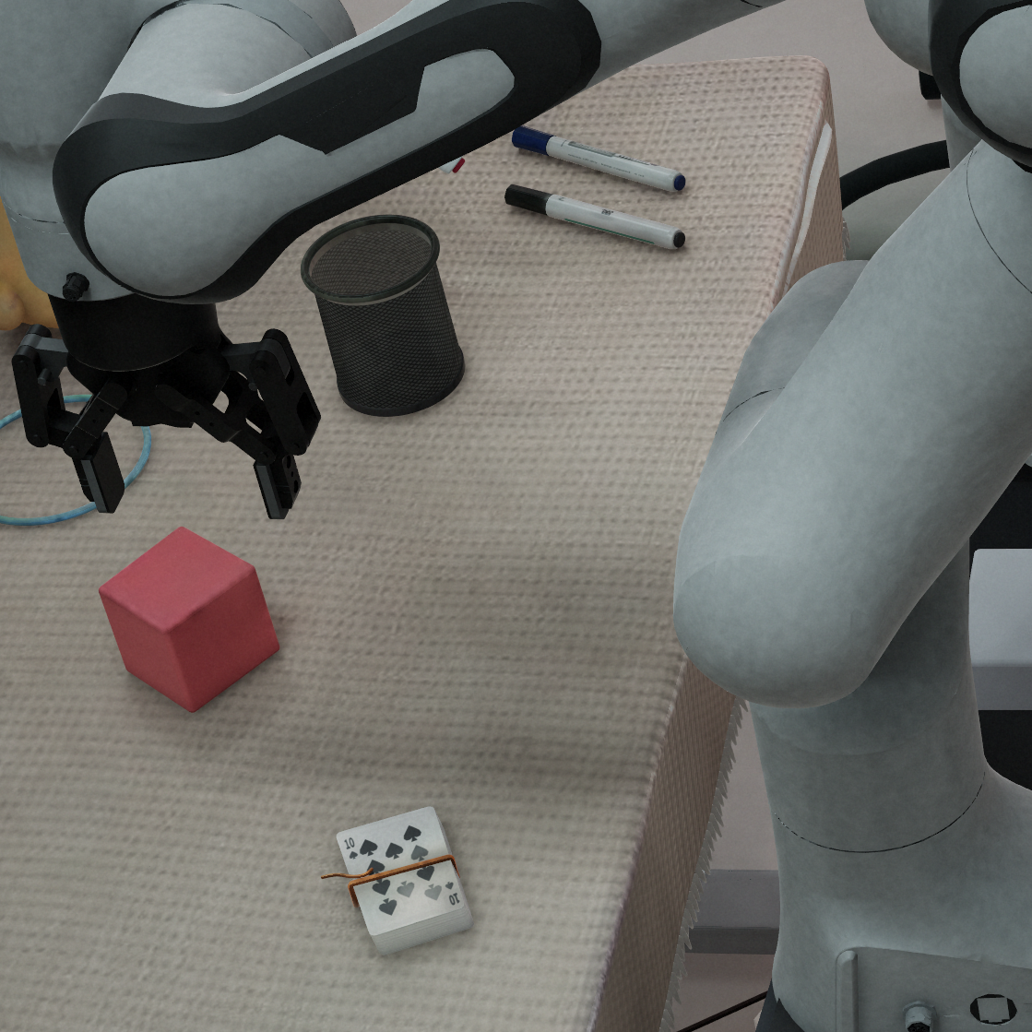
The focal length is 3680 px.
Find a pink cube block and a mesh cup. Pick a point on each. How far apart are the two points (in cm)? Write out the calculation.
Pink cube block: at (205, 631), depth ~ 215.9 cm
Mesh cup: at (372, 285), depth ~ 239.9 cm
Offset in the image plane ~ 23.7 cm
Depth offset = 239.9 - 215.9 = 24.0 cm
Straight-line distance = sqrt(offset in the image plane**2 + depth offset**2) = sqrt(23.7**2 + 24.0**2) = 33.7 cm
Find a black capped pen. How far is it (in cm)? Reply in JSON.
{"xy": [669, 231], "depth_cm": 244.4}
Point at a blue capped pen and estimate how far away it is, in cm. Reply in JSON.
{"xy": [672, 178], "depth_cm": 249.4}
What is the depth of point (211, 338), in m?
1.76
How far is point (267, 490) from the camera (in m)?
1.81
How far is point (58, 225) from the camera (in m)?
1.68
